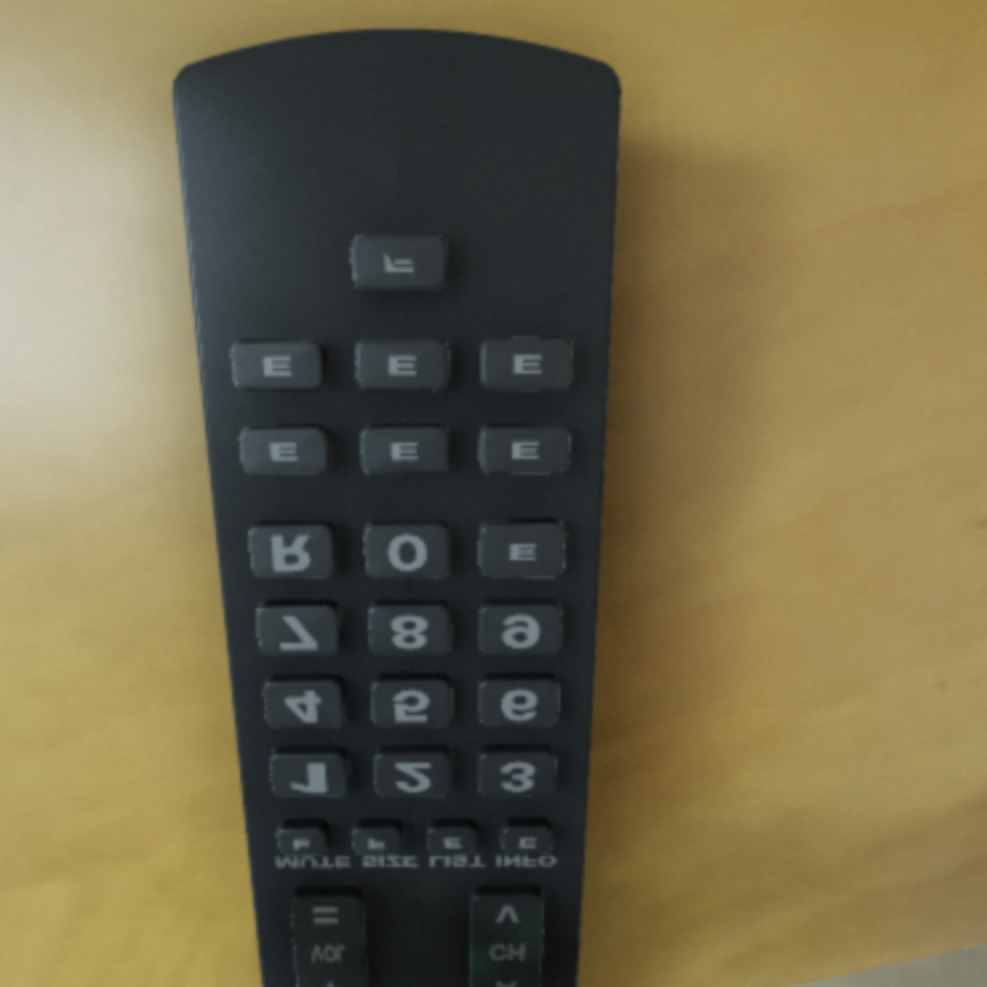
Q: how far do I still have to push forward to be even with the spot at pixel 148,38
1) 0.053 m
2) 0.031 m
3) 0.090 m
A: 2
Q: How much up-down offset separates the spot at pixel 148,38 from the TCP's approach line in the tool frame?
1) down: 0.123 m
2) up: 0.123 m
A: 2
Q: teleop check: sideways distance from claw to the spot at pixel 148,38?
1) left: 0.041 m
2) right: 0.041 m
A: 1
